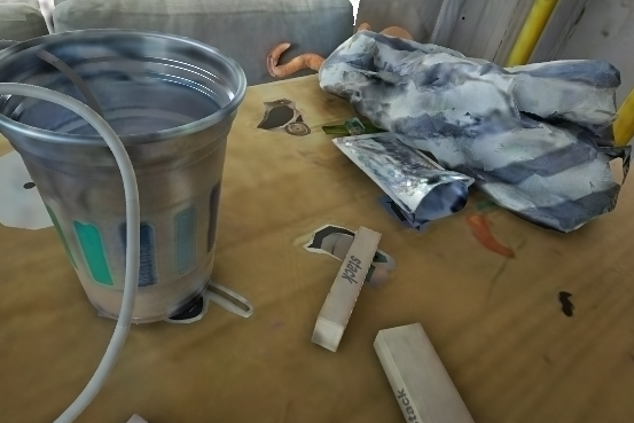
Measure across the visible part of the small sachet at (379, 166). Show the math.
True size ≈ 11.7 cm
Edge pixels: (331, 140), (459, 210)
Apparent size = √((459 - 331)² + (210 - 140)²) = 146 px
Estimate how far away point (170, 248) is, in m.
0.18
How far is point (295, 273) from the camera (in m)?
0.26
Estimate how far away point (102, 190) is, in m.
0.15
